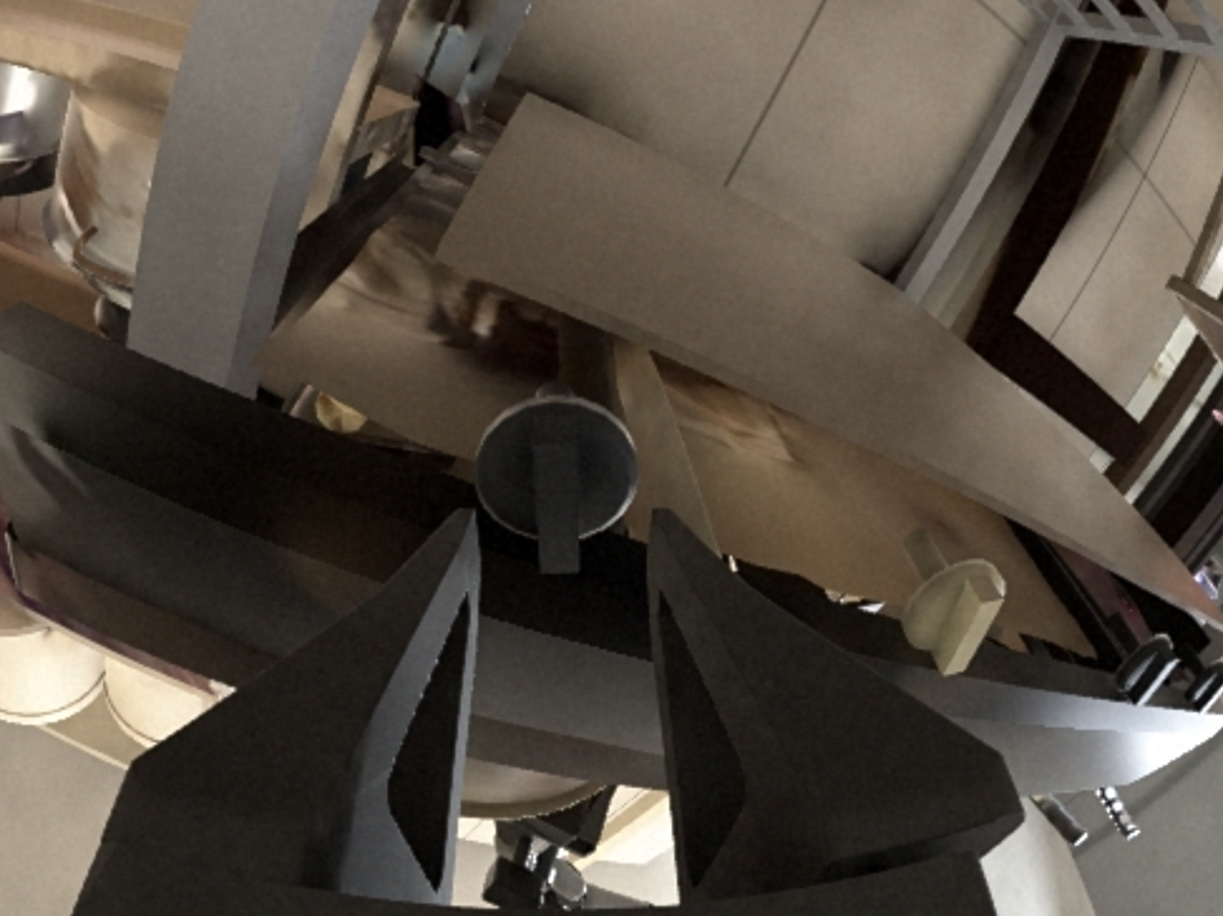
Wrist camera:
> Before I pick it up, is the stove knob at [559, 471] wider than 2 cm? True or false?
True.
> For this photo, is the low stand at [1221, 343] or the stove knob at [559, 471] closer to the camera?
The stove knob.
